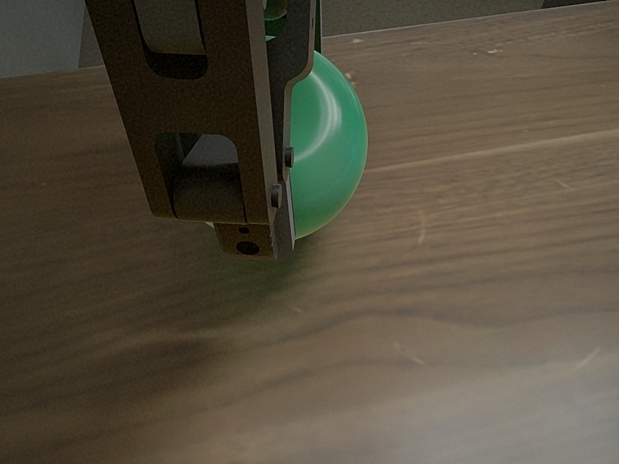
Relative to the camera, is the surface at (246,245) farther off than the surface at (559,270)? True or false?
=> False.
I need the actual distance from the surface at (490,271) to the surface at (559,270), not the on-screen one. Tell me briefly.
=> Looks like 2.7 cm.
how far the surface at (246,245) from the surface at (72,9)
Tell me briefly.
=> 193.1 cm or so.
The surface at (72,9) or the surface at (255,169), which one's closer? Tell me briefly.
=> The surface at (255,169), by the look of it.
Tell me how far into the scene the surface at (311,334) sits, measured from the camera. Tell me briefly.
=> Close to 19.8 cm.
What depth does the camera see the surface at (136,453) at? Tell me briefly.
=> About 17.4 cm from the camera.
